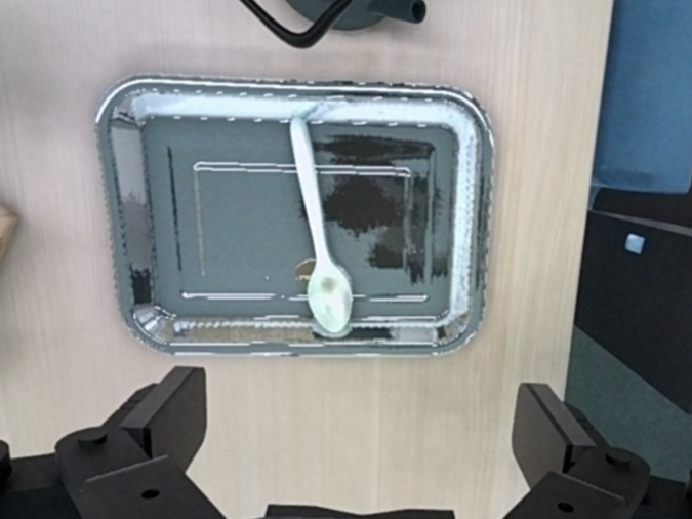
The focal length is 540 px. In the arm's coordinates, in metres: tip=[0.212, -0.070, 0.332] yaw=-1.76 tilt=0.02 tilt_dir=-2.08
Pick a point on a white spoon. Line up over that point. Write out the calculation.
White spoon: pixel (337, 295)
Going straight down, the gripper lands at: (361, 252)
Error right in the picture: about -0.016 m
Error up in the picture: about -0.033 m
Picture right, in the arm's axes = (cos(yaw), sin(yaw)) = (cos(-1.76), sin(-1.76)) = (-0.188, -0.982)
Picture up, in the arm's axes = (-sin(yaw), cos(yaw)) = (0.982, -0.188)
Move = error right * picture right + error up * picture up = -0.016 * (-0.188, -0.982) + (-0.033) * (0.982, -0.188) = (-0.029, 0.022) m
Target = tip + move = (0.212, -0.070) + (-0.029, 0.022) = (0.183, -0.048) m
Length of the move = sqrt((-0.029)^2 + 0.022^2) = 0.036 m
Lined up before the move (within 0.02 m)? 0.036 >= 0.02, so no
